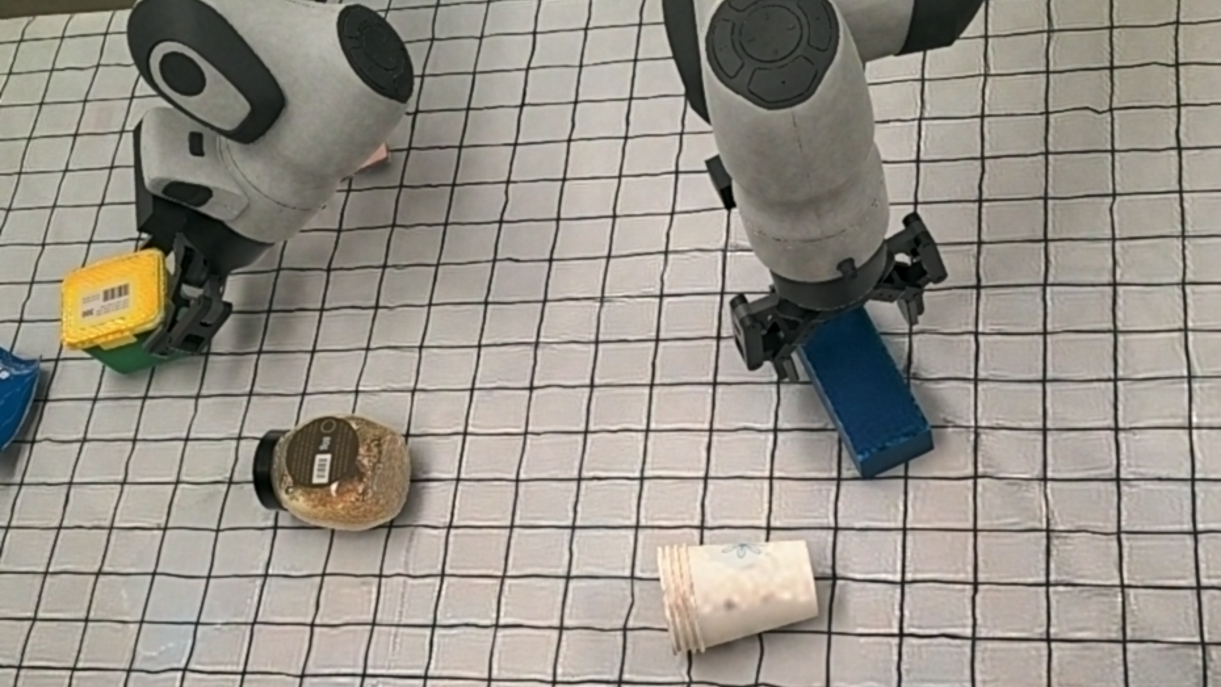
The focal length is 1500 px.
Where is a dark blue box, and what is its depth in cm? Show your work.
Position in the image: (852, 352)
Opposite edges: (827, 413), (901, 374)
Apparent span = sqrt((901 - 827)^2 + (413 - 374)^2) = 84 px
True span: about 6.1 cm
Depth = focal length * true span / apparent span = 1500 * 6.1 / 84 = 108.9 cm
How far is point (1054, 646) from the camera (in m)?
0.97
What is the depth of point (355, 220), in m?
1.24
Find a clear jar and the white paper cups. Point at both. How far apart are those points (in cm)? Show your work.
Clear jar: pixel (307, 461), depth: about 106.6 cm
White paper cups: pixel (717, 582), depth: about 96.8 cm
Difference across the image: about 29.9 cm
Depth difference = 106.6 - 96.8 = 9.8 cm
Distance = sqrt(difference across the image^2 + depth difference^2) = sqrt(29.9^2 + 9.8^2) = 31.5 cm
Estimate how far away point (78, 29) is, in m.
1.41
